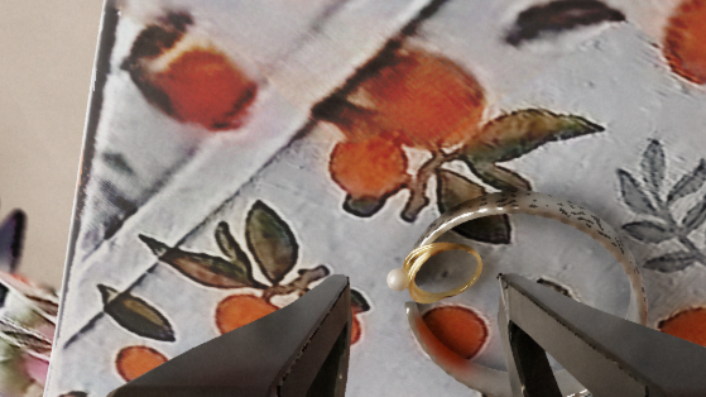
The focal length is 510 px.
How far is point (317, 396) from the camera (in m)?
0.109
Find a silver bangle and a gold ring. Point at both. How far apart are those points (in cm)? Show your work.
Silver bangle: pixel (433, 230), depth ≈ 13.5 cm
Gold ring: pixel (398, 282), depth ≈ 13.4 cm
Difference in the image plane ≈ 1.7 cm
Depth difference = 13.5 − 13.4 = 0.1 cm
Total distance = √(difference in the image plane² + depth difference²) = √(1.7² + 0.1²) = 1.7 cm
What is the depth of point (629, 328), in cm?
8.0
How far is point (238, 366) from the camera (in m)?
0.064
